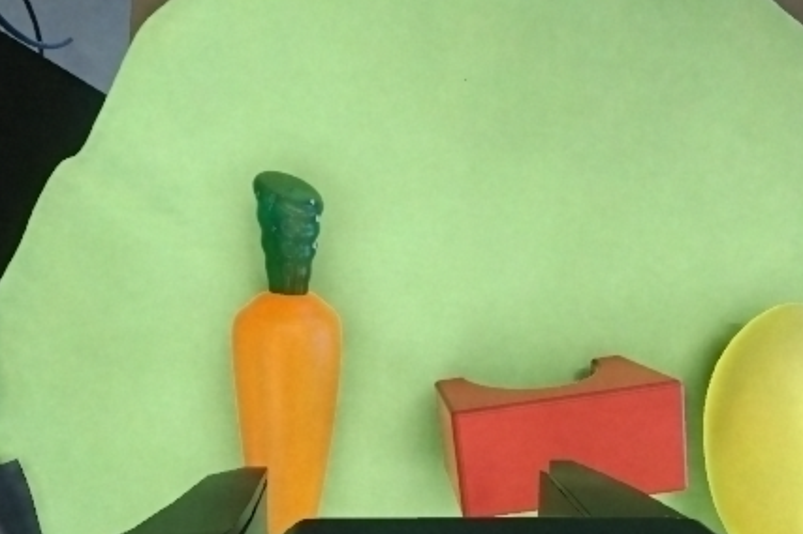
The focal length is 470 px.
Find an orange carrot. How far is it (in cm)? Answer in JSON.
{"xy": [284, 322], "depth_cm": 11.5}
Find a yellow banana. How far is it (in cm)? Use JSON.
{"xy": [773, 382], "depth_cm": 12.3}
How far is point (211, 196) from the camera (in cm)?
13.7
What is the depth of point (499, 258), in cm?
14.0
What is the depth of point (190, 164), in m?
0.14
